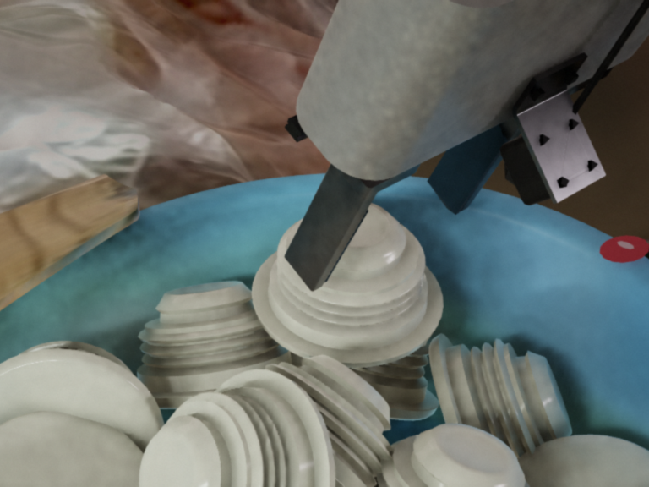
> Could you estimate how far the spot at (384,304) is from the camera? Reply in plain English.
Close to 576 millimetres.
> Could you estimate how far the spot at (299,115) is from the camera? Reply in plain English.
Close to 448 millimetres.
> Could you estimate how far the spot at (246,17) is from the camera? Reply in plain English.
Close to 912 millimetres.
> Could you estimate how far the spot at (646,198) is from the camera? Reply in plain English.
Close to 1999 millimetres.
